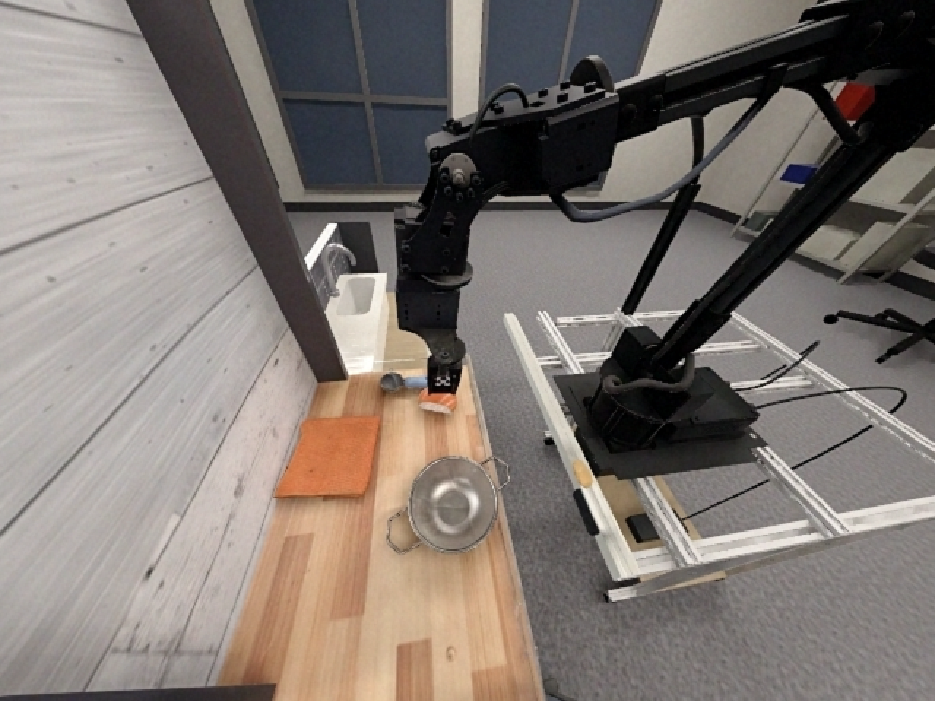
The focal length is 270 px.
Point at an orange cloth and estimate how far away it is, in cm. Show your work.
Pixel: (344, 459)
Edge pixels: (326, 417), (326, 496)
Size in the image = 496 - 417 = 79 px
True size ≈ 10.5 cm
Depth = focal length × true size / size in the image = 270 × 10.5 / 79 = 35.9 cm
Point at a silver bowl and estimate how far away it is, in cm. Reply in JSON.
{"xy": [459, 504], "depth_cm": 31.6}
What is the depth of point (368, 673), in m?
0.221
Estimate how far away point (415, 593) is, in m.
0.258
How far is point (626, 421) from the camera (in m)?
0.334
